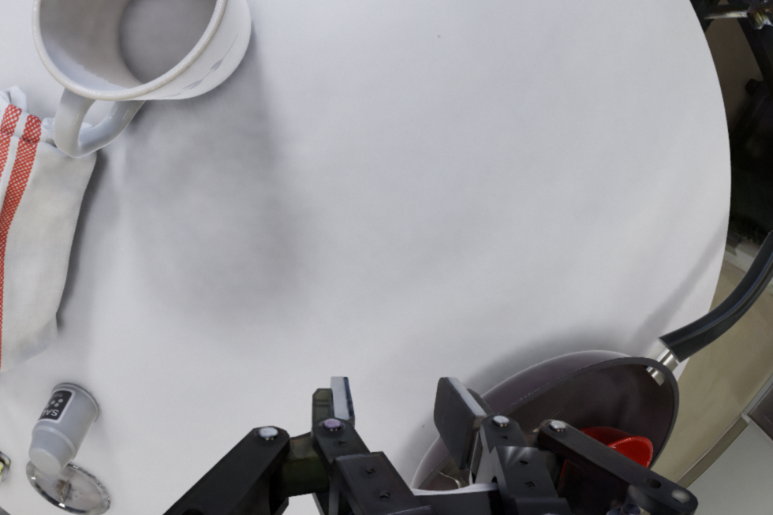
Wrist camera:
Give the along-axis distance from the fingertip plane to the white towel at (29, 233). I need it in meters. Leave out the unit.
0.049
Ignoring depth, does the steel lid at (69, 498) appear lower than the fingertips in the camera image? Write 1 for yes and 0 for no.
1
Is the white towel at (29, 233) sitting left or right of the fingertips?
left
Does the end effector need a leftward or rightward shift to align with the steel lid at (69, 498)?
left
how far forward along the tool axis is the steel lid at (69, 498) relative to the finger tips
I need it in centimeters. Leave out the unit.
15.7
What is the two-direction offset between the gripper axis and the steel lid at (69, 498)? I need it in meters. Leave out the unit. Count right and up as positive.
-0.299, -0.214
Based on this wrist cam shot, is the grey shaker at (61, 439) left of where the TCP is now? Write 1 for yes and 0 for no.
1
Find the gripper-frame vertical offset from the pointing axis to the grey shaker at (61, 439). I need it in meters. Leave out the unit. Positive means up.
-0.081
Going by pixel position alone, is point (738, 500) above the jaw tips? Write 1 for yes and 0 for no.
0
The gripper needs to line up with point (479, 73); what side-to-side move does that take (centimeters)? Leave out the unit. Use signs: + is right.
7.2
